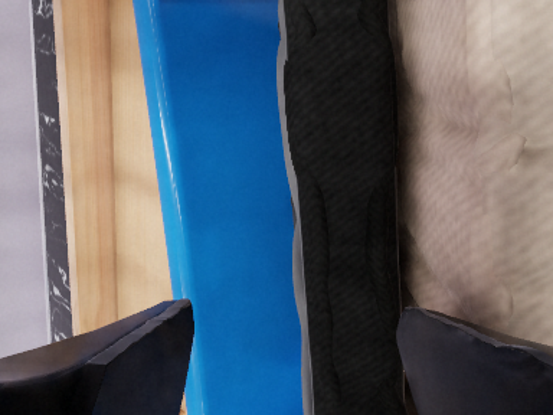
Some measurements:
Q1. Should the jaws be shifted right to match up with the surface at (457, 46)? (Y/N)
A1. Y

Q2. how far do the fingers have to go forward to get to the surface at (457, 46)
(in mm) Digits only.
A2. 14

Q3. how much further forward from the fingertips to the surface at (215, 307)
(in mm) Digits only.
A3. 115

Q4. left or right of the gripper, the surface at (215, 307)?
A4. left

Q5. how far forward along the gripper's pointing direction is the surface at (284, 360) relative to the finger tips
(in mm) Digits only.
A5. 119

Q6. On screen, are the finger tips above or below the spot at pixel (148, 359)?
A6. above

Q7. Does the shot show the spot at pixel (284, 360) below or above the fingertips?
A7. below

